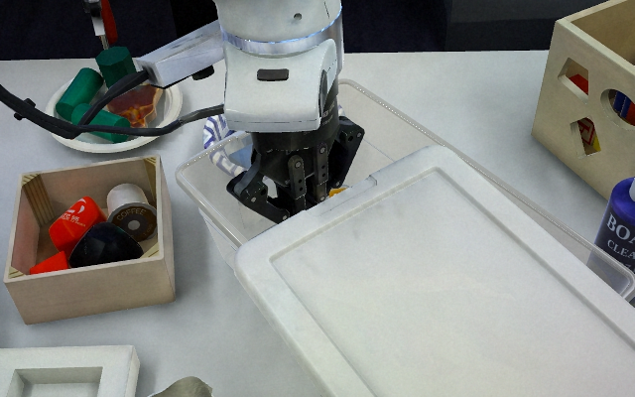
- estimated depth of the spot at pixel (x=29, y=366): 24 inches
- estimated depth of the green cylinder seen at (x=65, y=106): 33 inches
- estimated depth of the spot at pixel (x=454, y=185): 23 inches
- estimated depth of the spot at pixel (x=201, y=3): 40 inches
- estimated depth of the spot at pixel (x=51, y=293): 25 inches
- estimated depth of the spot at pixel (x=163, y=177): 29 inches
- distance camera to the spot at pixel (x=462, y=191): 23 inches
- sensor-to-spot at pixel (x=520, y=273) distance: 21 inches
